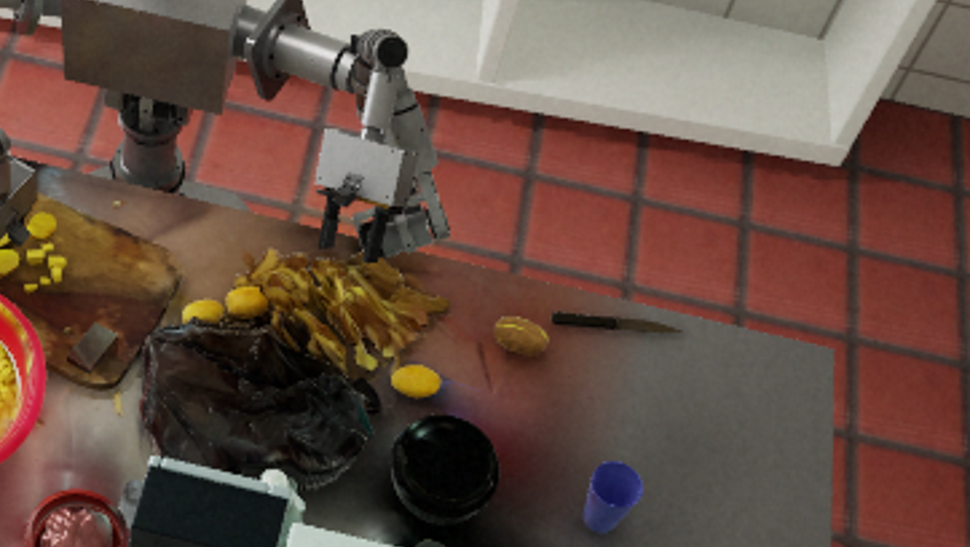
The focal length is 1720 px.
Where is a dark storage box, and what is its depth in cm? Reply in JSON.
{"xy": [183, 516], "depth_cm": 236.9}
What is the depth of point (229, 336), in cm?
279.2
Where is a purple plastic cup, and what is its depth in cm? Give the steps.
Pixel: (612, 505)
Edge pixels: (584, 518), (633, 469)
Apparent size = √((633 - 584)² + (518 - 469)²) = 69 px
Real size ≈ 11.2 cm
Depth = focal length × real size / apparent size = 1720 × 11.2 / 69 = 279.2 cm
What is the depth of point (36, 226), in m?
2.964
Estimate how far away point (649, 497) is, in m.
2.799
